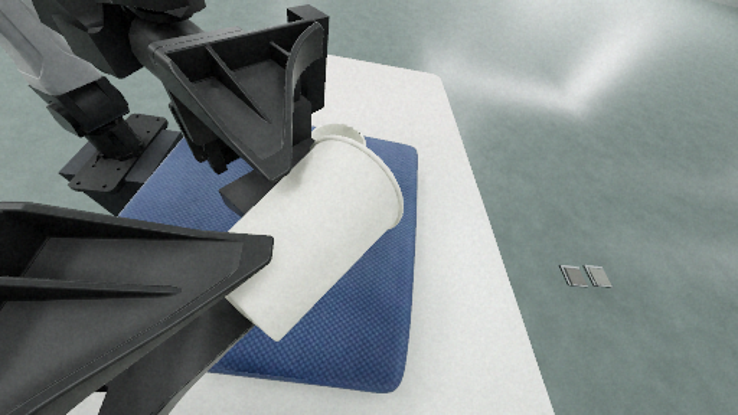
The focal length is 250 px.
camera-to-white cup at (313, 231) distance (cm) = 11.7
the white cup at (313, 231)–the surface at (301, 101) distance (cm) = 14.9
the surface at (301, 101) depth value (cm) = 21.8
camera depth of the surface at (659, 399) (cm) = 105.6
